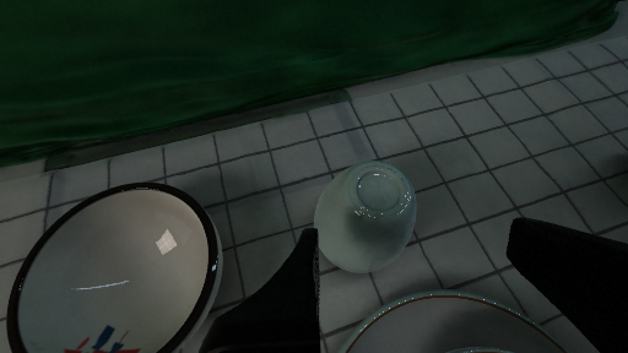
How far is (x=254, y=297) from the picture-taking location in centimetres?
6.5

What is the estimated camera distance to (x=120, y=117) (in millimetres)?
242

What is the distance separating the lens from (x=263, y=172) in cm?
23.4

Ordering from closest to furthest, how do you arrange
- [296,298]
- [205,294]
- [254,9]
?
[296,298] < [205,294] < [254,9]

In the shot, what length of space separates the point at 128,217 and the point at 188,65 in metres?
0.134

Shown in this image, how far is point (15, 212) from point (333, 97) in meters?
0.297

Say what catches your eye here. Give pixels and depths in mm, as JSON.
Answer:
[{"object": "plain pale cup", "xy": [363, 217], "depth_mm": 142}, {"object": "white bowl", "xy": [76, 287], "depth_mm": 170}]

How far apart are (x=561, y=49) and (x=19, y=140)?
0.577 m

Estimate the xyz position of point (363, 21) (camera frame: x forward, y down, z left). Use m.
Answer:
(0.239, -0.141, -0.045)

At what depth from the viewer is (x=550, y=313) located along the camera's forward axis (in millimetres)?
187

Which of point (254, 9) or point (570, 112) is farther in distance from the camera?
point (570, 112)

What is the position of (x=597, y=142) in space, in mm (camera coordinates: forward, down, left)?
(256, -33, -277)

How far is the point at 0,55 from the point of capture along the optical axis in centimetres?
19.0

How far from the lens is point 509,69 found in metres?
0.301

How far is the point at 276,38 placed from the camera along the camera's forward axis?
0.227 meters

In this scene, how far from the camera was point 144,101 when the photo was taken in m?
0.236

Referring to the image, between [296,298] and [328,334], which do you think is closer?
[296,298]

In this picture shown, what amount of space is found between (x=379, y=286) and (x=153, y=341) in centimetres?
15.1
